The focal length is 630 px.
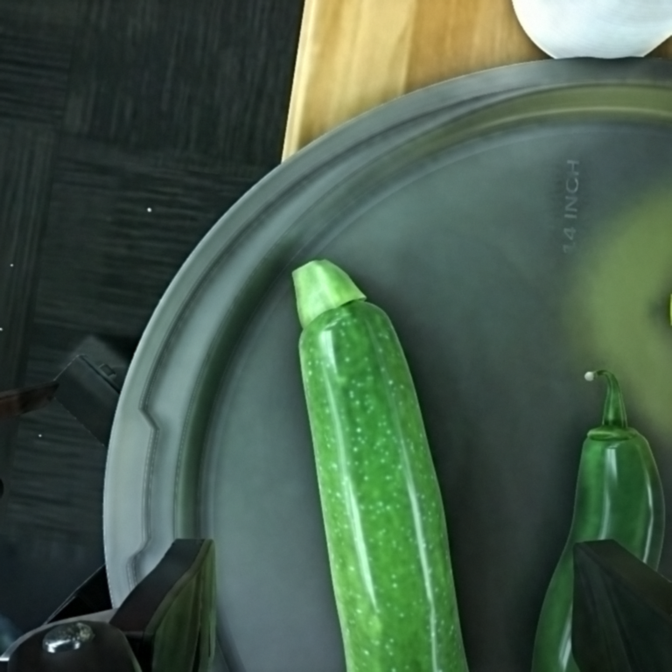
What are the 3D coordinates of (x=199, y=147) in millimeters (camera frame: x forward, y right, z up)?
(1002, -215, 298)

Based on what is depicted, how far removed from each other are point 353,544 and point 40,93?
104.1cm

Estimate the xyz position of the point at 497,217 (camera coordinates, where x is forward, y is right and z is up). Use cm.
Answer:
(23.6, 6.0, 4.4)

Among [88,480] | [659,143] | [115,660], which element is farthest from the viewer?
[88,480]

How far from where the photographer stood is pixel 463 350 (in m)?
0.23

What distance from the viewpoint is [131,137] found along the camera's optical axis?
1004mm

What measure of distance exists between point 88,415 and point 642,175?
0.85m

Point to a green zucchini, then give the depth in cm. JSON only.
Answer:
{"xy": [378, 484], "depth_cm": 19.7}

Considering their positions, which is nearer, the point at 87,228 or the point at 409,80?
the point at 409,80

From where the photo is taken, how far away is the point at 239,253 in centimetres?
23.0

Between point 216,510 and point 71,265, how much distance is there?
0.87m

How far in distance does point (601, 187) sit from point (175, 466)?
0.19 m

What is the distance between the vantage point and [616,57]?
0.736 ft

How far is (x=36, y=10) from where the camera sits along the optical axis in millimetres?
1009

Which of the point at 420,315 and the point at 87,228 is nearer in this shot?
the point at 420,315

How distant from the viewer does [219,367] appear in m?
0.23

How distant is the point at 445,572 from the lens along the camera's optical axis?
0.664 feet

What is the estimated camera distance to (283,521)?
236 millimetres
